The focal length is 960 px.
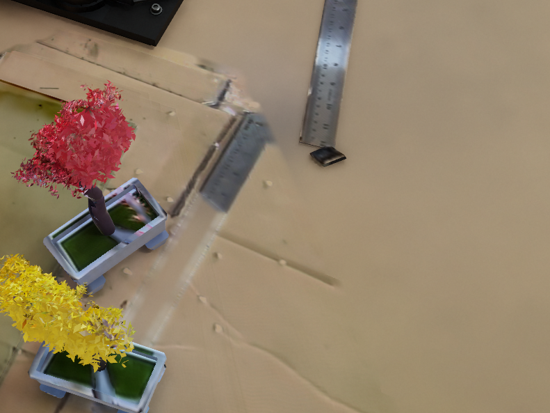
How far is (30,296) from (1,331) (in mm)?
241

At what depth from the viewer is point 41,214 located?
0.925 meters

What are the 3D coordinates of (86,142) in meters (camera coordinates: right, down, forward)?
(-0.140, -0.047, 0.709)

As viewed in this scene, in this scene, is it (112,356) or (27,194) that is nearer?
(112,356)

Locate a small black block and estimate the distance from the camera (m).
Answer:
(334, 156), 0.951 m

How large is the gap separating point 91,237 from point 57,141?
18.0 centimetres

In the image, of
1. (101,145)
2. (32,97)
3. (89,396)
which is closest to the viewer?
(101,145)

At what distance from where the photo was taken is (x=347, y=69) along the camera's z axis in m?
1.010

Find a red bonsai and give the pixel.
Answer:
(104, 221)

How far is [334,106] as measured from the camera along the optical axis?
3.236ft

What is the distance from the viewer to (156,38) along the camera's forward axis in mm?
1014

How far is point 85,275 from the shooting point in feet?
2.779

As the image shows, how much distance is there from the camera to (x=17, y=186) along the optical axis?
0.941 m

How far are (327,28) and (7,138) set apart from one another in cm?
35.6

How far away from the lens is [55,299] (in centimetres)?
66.4

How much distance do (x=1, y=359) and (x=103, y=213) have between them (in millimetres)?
161

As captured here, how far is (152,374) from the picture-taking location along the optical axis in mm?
801

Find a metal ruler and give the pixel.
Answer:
(337, 34)

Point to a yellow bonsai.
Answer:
(61,362)

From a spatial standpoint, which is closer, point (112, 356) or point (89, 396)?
point (112, 356)

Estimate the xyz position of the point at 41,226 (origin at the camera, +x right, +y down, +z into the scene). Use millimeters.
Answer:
(-225, 19, 919)
